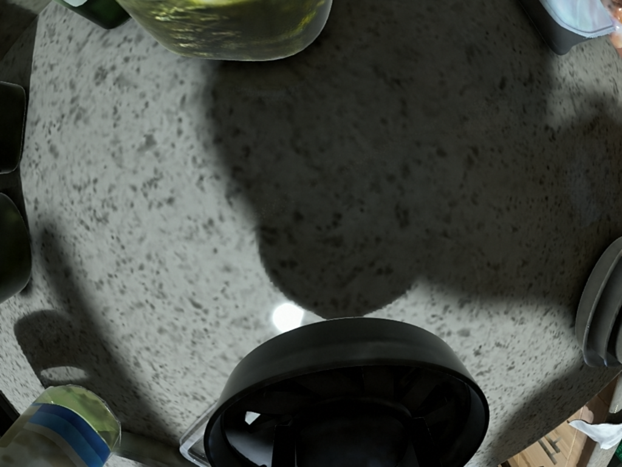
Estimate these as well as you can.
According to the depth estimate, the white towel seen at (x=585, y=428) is 31.9 centimeters from the camera.
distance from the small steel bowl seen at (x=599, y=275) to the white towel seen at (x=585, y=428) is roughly 48.3 centimeters
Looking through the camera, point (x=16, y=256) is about 14.4 centimeters away.
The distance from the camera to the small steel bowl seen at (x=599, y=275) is 16.1 centimeters.
